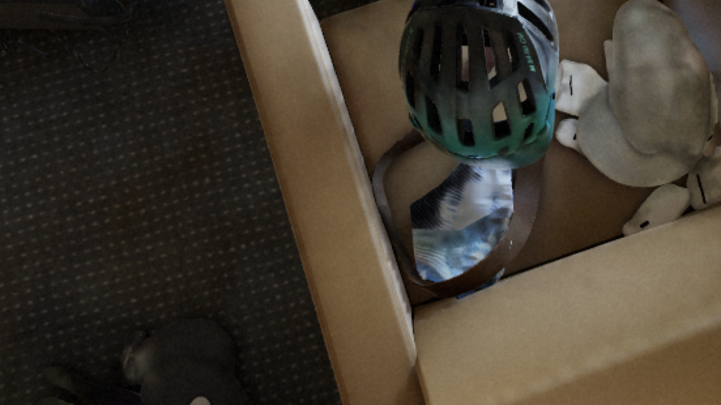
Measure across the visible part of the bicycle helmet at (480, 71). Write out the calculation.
Real span ≈ 21.4 cm
Endpoints: (398, 71), (557, 71)
Span in the image = 557 − 398 = 159 px
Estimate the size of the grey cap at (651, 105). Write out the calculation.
Real span ≈ 26.2 cm
Endpoints: (623, 184), (682, 21)
Span in the image = √((682 − 623)² + (184 − 21)²) = 173 px
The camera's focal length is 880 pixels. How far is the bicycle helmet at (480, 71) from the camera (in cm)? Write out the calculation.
Distance from the camera = focal length × real span ÷ span in the image = 880 × 21.4 ÷ 159 = 118.4 cm
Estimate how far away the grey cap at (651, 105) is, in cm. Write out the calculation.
Distance from the camera = focal length × real span ÷ span in the image = 880 × 26.2 ÷ 173 = 133.3 cm
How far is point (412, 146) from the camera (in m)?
1.42
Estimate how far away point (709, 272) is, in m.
1.04
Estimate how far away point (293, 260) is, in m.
1.85
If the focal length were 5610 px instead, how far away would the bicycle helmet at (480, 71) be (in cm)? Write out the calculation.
Distance from the camera = focal length × real span ÷ span in the image = 5610 × 21.4 ÷ 159 = 755.1 cm
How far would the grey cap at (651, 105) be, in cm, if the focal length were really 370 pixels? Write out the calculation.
Distance from the camera = focal length × real span ÷ span in the image = 370 × 26.2 ÷ 173 = 56.0 cm
